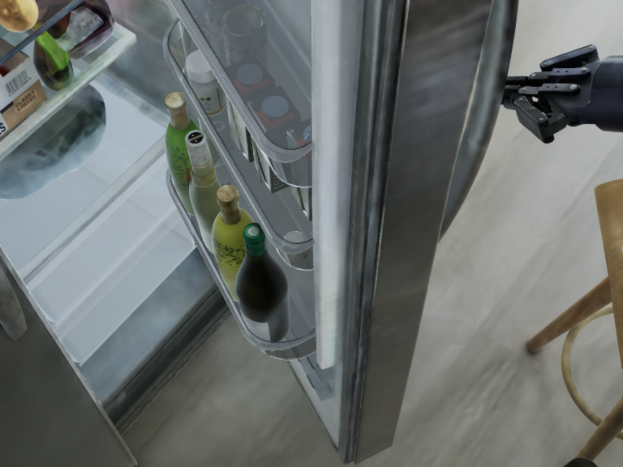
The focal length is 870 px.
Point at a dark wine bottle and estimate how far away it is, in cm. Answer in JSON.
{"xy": [264, 293], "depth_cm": 117.1}
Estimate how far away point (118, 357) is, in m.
1.835
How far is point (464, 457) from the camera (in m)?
1.858
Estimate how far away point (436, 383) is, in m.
1.948
